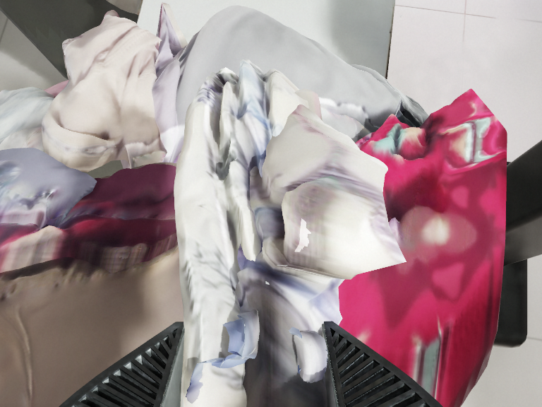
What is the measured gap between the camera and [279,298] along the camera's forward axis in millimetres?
136

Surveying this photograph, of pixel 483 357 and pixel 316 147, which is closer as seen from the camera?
pixel 316 147

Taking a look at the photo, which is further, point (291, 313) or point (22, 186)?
point (22, 186)

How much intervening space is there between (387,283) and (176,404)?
0.652 feet

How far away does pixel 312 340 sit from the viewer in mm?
125

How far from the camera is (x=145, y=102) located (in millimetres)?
343

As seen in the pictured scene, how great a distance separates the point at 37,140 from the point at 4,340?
0.170 meters

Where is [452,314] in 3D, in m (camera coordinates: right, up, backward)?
(0.112, -0.069, -0.301)

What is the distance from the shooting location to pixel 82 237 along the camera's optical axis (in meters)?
0.299

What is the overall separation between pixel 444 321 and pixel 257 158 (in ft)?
0.640

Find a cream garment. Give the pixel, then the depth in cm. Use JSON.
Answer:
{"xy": [101, 85], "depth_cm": 34.2}

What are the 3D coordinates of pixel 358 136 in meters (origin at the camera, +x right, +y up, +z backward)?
(0.065, 0.051, -0.365)

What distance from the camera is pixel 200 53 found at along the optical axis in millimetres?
343

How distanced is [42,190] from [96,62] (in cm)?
10.4

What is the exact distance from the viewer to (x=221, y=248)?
15.2 cm

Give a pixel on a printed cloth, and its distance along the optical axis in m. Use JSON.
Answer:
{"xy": [252, 258], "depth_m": 0.147}

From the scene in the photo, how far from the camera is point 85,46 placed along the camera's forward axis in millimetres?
351

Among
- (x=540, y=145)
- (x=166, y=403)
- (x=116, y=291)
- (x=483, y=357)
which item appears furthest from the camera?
(x=540, y=145)

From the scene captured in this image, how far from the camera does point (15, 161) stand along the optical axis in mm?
318
